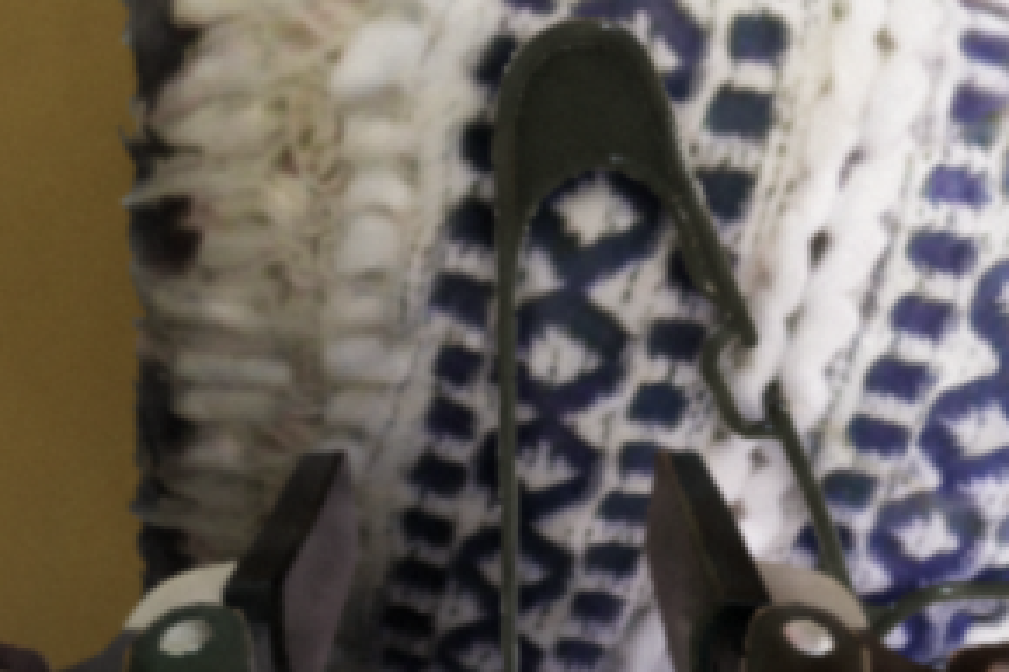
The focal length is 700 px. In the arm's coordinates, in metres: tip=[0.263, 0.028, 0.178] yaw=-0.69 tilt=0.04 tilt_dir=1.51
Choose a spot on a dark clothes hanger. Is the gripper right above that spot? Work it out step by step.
Dark clothes hanger: pixel (603, 74)
Spot straight below the gripper: (512, 321)
Gap right in the image ≈ 0.023 m
Gap up in the image ≈ 0.067 m
Image right, in the arm's axes = (cos(yaw), sin(yaw)) = (cos(-0.69), sin(-0.69)) = (0.771, -0.637)
Image up, in the arm's axes = (-sin(yaw), cos(yaw)) = (0.637, 0.771)
Move = gap right * image right + gap up * image up = 0.023 * (0.771, -0.637) + 0.067 * (0.637, 0.771) = (0.060, 0.037) m
Target = tip + move = (0.263, 0.028) + (0.060, 0.037) = (0.323, 0.065) m
Distance to move = sqrt(0.060^2 + 0.037^2) = 0.070 m
Lined up (within 0.02 m)? 0.070 >= 0.02, so no
